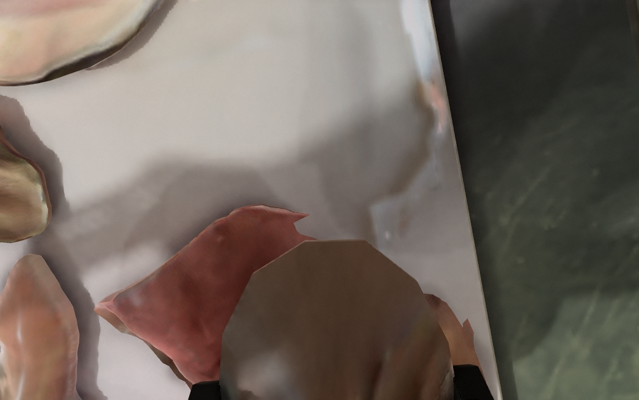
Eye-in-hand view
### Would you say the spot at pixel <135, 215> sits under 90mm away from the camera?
no

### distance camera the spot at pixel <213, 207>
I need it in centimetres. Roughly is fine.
21cm

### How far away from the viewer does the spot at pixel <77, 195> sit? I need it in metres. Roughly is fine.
0.21m

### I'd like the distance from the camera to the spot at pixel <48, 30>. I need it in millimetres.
172mm

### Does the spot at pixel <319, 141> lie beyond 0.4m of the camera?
no

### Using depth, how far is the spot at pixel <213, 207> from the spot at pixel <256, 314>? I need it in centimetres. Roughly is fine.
6cm

